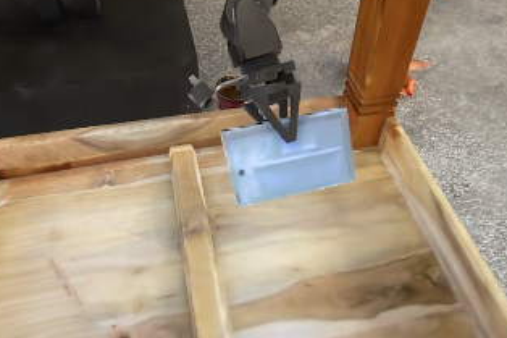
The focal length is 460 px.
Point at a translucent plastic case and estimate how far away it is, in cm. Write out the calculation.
Location: (293, 167)
Opposite edges: (227, 169), (351, 144)
Span in pixels = √((351 − 227)² + (169 − 144)²) = 126 px
True span ≈ 18.0 cm
Distance = focal length × true span ÷ span in pixels = 460 × 18.0 ÷ 126 = 65.7 cm
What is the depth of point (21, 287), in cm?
60.5
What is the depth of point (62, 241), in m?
0.66
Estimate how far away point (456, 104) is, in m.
1.53
